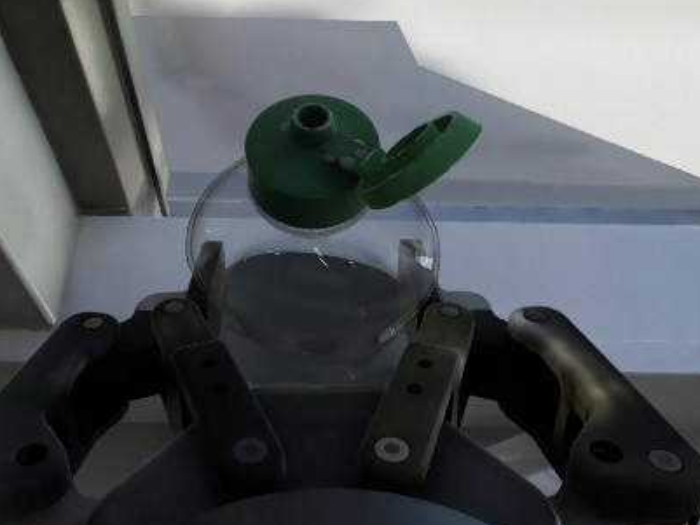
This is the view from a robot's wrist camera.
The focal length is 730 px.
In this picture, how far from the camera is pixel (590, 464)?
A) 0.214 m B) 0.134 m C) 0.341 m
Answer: B
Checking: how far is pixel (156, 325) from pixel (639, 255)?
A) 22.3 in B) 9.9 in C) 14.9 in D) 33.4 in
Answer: C
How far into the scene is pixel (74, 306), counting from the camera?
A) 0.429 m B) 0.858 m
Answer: A
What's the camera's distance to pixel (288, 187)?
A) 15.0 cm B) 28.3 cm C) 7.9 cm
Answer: A
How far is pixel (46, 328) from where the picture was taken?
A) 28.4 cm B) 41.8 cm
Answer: B
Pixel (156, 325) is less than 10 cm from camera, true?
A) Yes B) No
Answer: B
